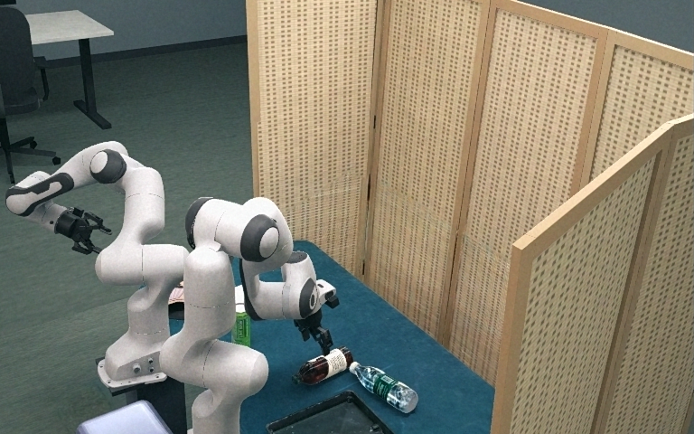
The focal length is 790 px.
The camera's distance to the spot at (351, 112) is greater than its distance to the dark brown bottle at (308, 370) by 0.7 metres.
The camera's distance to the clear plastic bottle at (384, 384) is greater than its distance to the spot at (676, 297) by 0.5 metres.
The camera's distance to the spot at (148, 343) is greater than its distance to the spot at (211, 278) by 0.6 metres.
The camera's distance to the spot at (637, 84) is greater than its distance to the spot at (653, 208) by 0.5 metres.
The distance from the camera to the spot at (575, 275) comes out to 1.2 metres.
